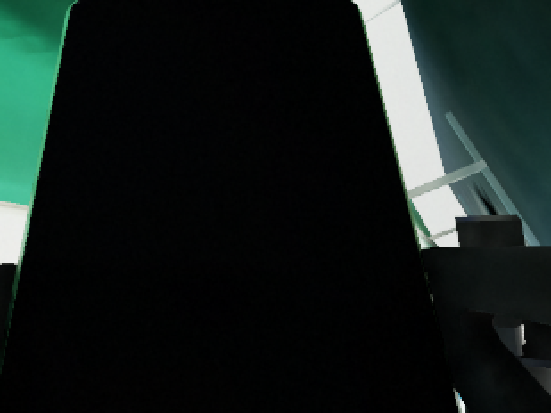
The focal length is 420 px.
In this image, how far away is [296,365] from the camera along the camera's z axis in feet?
0.262

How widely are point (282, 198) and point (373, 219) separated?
0.061 ft

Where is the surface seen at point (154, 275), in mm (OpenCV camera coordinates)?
(-25, 12, 79)

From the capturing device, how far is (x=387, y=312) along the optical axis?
3.40 inches

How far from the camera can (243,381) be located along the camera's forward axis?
0.253 feet

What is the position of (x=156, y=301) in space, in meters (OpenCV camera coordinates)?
(-0.024, 0.017, 0.078)

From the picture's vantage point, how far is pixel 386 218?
3.64 inches

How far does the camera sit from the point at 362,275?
8.8 centimetres

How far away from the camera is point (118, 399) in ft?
0.236

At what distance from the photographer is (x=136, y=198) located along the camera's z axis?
0.083 m

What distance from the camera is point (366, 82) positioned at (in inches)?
4.08

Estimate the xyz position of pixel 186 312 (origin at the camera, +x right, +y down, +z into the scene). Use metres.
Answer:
(-0.018, 0.019, 0.079)

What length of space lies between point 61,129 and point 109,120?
0.036 ft

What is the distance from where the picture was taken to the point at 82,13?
0.315 ft
